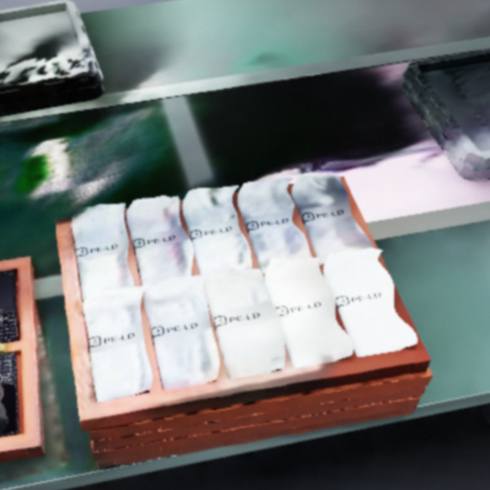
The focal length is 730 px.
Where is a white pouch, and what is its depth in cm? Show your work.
Position in the image: (121, 350)
Endpoints: (89, 345), (144, 341)
Apparent span = √((144 - 89)² + (345 - 341)²) = 55 px
Real span ≈ 6.5 cm
Distance from the camera = focal length · real span / apparent span = 730 · 6.5 / 55 = 86.3 cm
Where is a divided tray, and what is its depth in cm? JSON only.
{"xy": [25, 448], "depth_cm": 90.8}
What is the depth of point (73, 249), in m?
0.962
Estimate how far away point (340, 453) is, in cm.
175.3
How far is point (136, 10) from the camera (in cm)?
152.5
